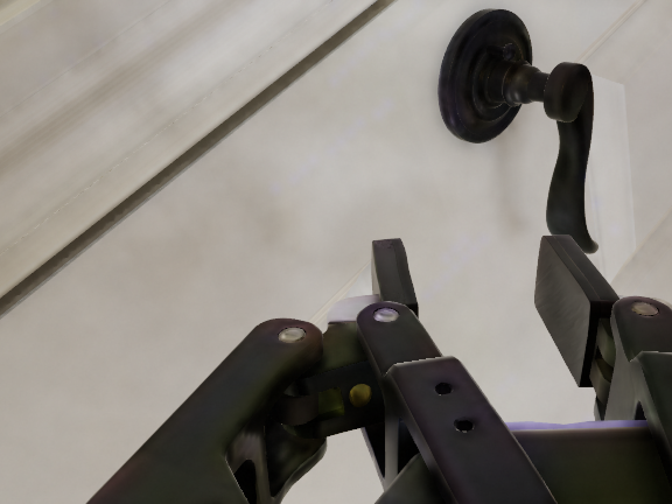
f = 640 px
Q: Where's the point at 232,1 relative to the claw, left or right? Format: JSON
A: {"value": "left"}
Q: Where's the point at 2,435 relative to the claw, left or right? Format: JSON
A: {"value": "left"}
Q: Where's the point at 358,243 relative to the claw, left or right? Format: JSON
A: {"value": "left"}
